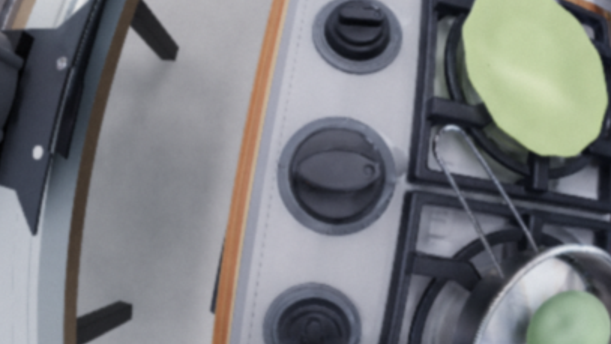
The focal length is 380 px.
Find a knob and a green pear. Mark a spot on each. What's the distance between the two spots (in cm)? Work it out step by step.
Knob: at (335, 158), depth ≈ 16.4 cm
Green pear: at (569, 323), depth ≈ 12.5 cm
Offset across the image ≈ 11.9 cm
Depth offset = 16.4 - 12.5 = 3.9 cm
Total distance = sqrt(offset across the image^2 + depth offset^2) = sqrt(11.9^2 + 3.9^2) = 12.5 cm
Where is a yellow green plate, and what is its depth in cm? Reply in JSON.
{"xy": [526, 29], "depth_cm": 17.3}
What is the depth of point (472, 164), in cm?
18.7
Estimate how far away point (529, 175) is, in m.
0.172
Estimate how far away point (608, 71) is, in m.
0.184
